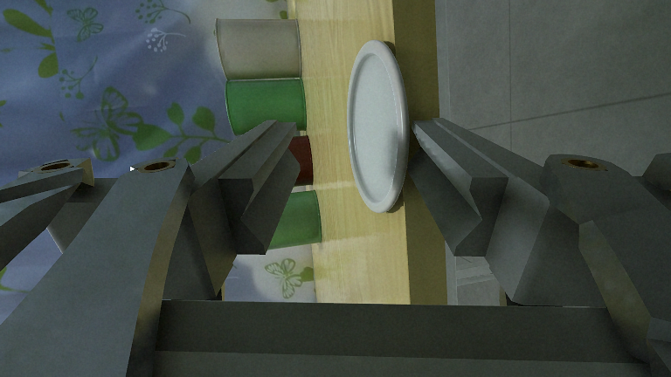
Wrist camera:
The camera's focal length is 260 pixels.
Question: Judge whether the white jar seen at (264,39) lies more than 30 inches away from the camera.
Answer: No

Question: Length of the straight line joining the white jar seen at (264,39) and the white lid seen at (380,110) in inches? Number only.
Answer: 16.4

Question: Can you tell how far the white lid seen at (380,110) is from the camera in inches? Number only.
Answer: 5.0

